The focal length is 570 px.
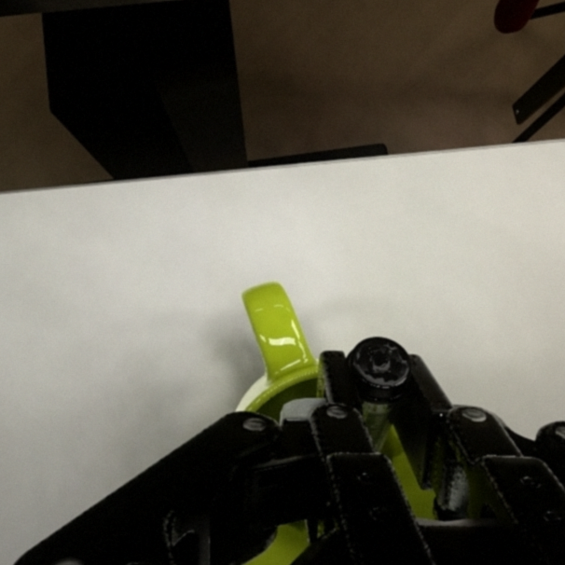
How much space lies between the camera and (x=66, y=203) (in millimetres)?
289

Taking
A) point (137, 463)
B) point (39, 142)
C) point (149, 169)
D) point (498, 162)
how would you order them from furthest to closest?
point (39, 142) > point (149, 169) > point (498, 162) > point (137, 463)

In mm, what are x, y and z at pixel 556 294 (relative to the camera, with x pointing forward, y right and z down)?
(295, 141, 6)

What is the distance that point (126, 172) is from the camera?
792 mm

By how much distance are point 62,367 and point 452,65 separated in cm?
99.4

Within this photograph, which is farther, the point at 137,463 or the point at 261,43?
the point at 261,43

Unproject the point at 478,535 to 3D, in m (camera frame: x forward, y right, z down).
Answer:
(0.093, 0.032, 0.041)

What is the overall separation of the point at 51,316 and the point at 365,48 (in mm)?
936

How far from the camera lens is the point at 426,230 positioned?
11.61 inches

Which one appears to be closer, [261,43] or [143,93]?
[143,93]

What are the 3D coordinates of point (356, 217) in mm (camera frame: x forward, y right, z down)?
(294, 38, -33)

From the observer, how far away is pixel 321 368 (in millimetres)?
160

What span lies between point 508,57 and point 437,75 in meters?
0.14

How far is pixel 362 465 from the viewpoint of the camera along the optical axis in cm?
9.8

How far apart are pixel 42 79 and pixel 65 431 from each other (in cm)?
93.0

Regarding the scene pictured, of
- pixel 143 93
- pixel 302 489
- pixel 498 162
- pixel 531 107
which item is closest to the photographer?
pixel 302 489

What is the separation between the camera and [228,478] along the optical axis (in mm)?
106

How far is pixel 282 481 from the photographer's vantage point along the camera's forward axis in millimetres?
117

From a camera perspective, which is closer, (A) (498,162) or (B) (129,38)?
(A) (498,162)

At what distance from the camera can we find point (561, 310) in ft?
0.96

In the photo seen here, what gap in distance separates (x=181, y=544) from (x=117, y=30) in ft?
1.94

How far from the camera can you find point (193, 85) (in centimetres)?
54.7

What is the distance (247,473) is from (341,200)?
200mm
